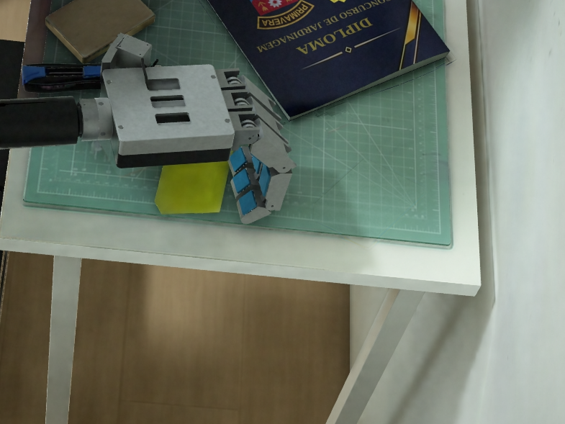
Of the two, the navy diploma @ (319, 0) and pixel (33, 328), the one nearest the camera is the navy diploma @ (319, 0).
The 3D distance between the brown block @ (86, 39) and pixel (158, 168) comes to 0.18 metres.
Of pixel (412, 68) and pixel (271, 155), nearest the camera position is pixel (271, 155).
The estimated depth of the utility knife @ (37, 83) from the camera is 1.58 metres.
